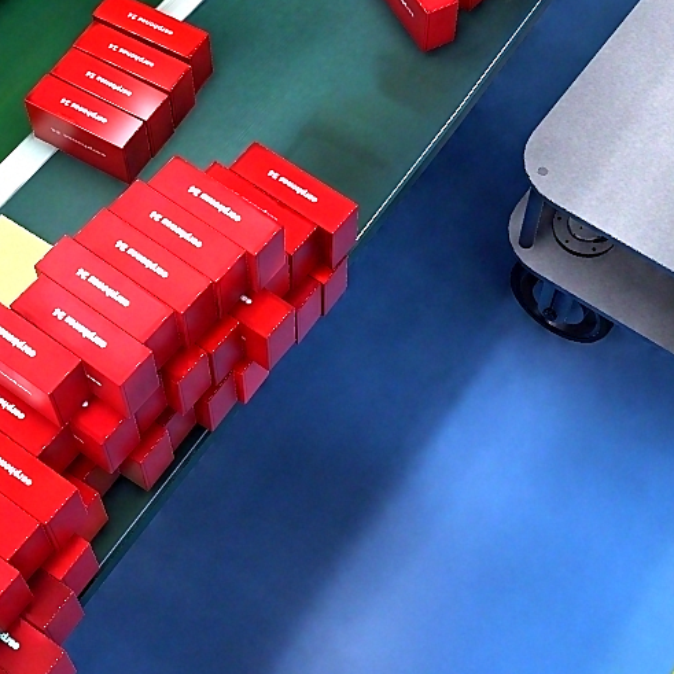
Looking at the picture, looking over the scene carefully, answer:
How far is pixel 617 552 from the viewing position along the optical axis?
188.3 cm

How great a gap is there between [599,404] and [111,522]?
93.7cm

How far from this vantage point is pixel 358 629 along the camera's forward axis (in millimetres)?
1828

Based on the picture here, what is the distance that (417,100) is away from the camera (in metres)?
1.493

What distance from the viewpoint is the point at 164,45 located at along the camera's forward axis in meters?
1.443

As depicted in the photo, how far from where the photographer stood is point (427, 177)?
217.7cm

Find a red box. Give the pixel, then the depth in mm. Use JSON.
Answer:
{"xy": [168, 36], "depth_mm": 1450}

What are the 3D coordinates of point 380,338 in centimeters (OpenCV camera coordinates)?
(6.5, 0.2, 203.8)

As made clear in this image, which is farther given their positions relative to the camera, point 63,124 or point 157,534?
point 157,534

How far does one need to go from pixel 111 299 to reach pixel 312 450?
2.751 feet

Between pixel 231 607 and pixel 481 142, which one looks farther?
pixel 481 142

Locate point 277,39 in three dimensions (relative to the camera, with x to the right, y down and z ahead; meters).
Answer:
(-0.066, -0.332, 1.533)

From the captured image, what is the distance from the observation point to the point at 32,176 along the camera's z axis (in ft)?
4.726

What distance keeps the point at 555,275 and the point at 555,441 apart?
0.286 meters

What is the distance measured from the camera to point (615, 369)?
2016 millimetres

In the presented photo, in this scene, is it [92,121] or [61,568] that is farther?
[92,121]

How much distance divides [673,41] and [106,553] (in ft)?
3.319

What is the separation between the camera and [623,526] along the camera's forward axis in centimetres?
190.1
